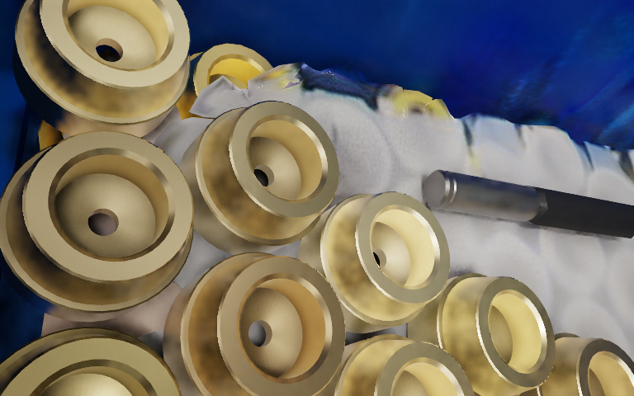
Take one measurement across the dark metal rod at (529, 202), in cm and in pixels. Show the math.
Physical span ~ 1.4 cm
Opposite edges: (526, 222), (532, 186)
Span in pixels = sqrt((532 - 526)**2 + (222 - 186)**2) = 36 px
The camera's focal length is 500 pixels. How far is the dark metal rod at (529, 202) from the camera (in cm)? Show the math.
Depth = focal length * physical span / span in pixels = 500 * 1.4 / 36 = 19.4 cm
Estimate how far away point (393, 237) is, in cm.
15.4
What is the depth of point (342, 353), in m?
0.118
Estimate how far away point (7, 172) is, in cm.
16.2
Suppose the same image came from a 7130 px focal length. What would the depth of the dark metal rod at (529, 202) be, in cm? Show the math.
Depth = focal length * physical span / span in pixels = 7130 * 1.4 / 36 = 277.3 cm
